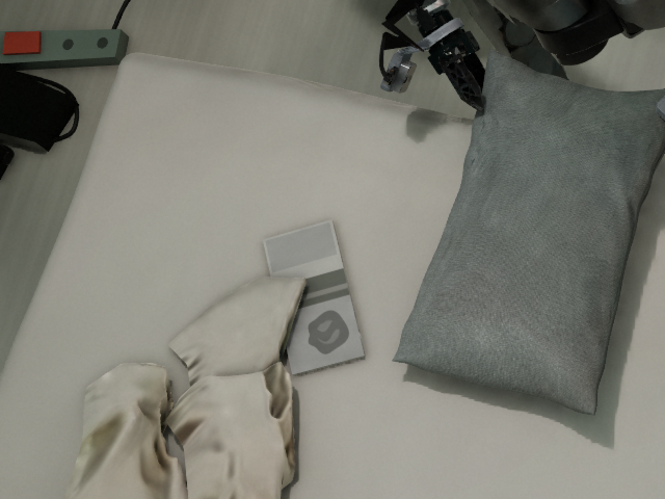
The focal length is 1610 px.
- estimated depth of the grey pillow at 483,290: 2.01 m
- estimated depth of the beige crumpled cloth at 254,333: 2.22 m
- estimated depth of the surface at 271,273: 2.27 m
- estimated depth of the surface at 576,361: 1.95 m
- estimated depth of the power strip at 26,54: 3.02 m
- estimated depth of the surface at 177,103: 2.44 m
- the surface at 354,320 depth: 2.20 m
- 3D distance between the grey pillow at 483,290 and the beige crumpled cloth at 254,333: 0.37 m
